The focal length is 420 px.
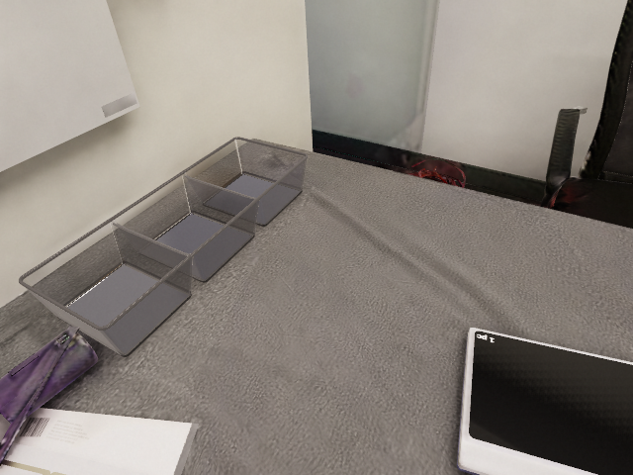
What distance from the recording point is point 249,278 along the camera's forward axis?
0.46 m

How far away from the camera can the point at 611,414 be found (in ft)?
1.02

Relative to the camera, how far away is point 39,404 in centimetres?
33.7

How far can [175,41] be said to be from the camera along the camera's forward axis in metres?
0.53

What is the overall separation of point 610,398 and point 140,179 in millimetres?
545

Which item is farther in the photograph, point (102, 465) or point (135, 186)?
point (135, 186)

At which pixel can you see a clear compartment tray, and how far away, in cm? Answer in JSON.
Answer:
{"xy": [222, 215], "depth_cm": 52.5}

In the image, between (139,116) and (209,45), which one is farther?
(209,45)

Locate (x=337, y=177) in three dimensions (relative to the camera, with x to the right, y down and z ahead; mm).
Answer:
(31, -88, 613)

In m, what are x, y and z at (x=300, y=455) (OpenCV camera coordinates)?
(-0.012, 0.163, 0.312)

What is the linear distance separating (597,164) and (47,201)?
1.16m

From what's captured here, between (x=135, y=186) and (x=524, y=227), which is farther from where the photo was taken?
(x=135, y=186)

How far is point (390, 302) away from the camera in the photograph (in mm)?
424

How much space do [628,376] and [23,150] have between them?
0.56 m

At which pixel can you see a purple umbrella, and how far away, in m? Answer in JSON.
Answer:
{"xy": [20, 404], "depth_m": 0.325}

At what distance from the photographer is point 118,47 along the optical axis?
0.44 metres

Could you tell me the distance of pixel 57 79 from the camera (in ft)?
1.31

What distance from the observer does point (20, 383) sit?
1.076 ft

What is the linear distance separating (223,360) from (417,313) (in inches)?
7.53
